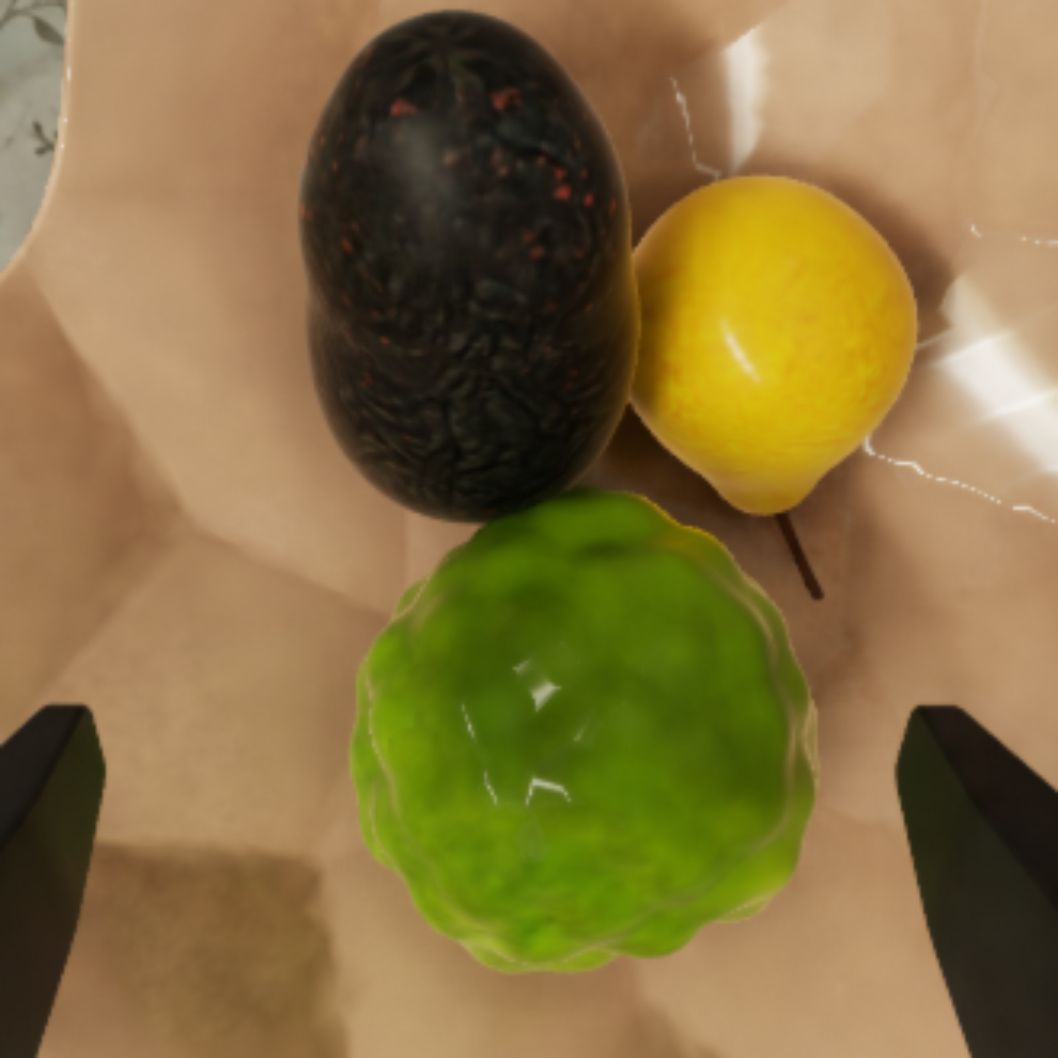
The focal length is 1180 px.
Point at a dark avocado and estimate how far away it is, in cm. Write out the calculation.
Location: (520, 322)
Edge pixels: (304, 277), (631, 256)
Span in the image = √((631 - 304)² + (277 - 256)²) = 328 px
Physical span ≈ 4.7 cm
Depth = focal length · physical span / span in the image = 1180 · 4.7 / 328 = 16.9 cm
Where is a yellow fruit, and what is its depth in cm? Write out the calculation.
Location: (738, 367)
Edge pixels: (707, 480), (818, 189)
Span in the image = √((818 - 707)² + (480 - 189)²) = 311 px
Physical span ≈ 5.4 cm
Depth = focal length · physical span / span in the image = 1180 · 5.4 / 311 = 20.5 cm
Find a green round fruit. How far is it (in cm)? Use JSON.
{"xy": [597, 783], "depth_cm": 15.9}
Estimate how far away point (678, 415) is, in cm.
20.3
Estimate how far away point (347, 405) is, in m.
0.18
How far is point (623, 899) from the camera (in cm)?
16.7
